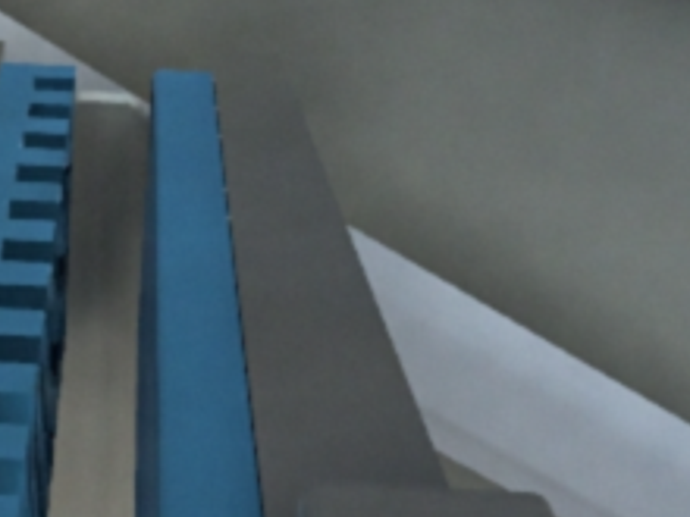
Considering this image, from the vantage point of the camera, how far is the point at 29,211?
0.07 meters

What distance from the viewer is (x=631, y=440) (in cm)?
11.0

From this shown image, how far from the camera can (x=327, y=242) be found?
0.06 meters

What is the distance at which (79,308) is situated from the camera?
0.290 ft

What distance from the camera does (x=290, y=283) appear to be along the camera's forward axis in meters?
0.06

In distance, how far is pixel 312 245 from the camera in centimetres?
6.4

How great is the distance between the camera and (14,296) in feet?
0.19
